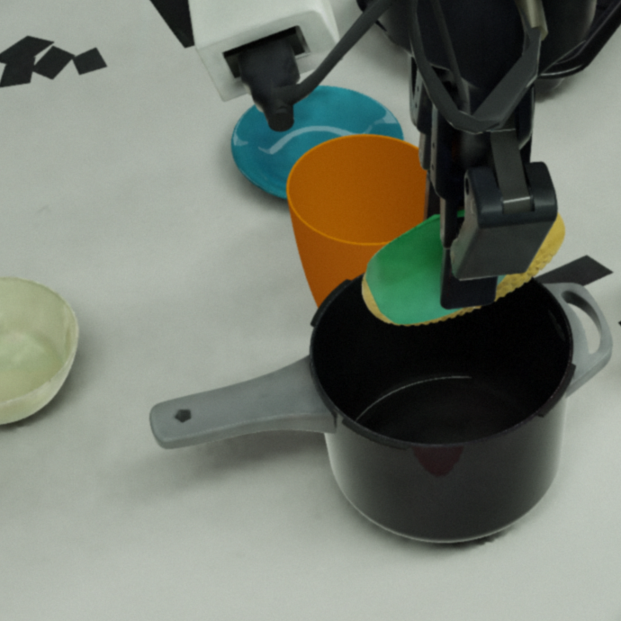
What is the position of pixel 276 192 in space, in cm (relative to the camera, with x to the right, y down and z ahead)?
(-1.8, -6.5, 78.5)

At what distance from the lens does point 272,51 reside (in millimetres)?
391

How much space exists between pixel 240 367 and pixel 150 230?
11.1 cm

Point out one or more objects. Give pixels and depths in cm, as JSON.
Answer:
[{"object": "black pot", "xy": [474, 463], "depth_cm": 58.4}, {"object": "toy corn", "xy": [394, 275], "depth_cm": 56.5}]

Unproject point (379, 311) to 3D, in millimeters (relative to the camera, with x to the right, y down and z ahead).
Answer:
(28, 1, 576)

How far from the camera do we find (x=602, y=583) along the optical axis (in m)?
0.630

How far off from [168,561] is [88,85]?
1.122ft

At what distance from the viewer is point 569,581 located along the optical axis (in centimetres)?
63.1

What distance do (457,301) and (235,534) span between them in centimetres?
16.6

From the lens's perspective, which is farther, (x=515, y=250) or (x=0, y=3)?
(x=0, y=3)

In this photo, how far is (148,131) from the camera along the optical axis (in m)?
0.838

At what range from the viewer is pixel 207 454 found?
26.79 inches

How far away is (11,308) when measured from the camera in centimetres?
71.7

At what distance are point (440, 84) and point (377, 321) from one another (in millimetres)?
292

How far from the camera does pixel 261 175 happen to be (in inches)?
31.38

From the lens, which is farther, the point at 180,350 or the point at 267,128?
the point at 267,128

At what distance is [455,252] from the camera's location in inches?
20.05

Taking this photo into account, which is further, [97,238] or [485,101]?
[97,238]
